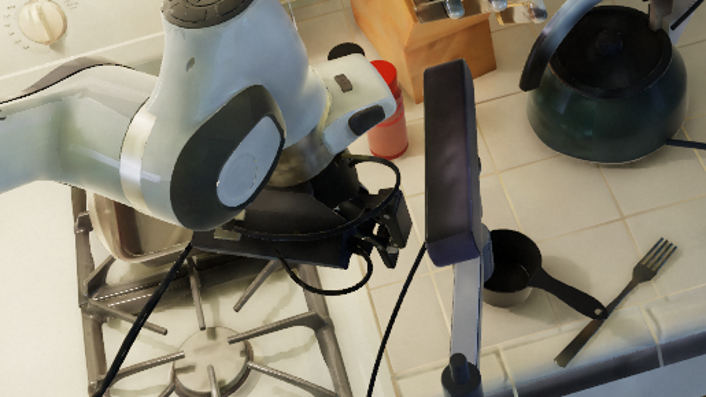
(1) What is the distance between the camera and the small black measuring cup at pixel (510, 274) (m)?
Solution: That's 1.21 m.
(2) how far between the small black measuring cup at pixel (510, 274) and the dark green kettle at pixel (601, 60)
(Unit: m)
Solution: About 0.25 m apart.
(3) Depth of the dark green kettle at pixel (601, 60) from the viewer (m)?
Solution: 1.23 m or so.
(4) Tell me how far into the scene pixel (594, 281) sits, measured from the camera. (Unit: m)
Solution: Pixel (594, 281) sits about 1.19 m away.
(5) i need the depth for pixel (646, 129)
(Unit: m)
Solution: 1.23 m or so.
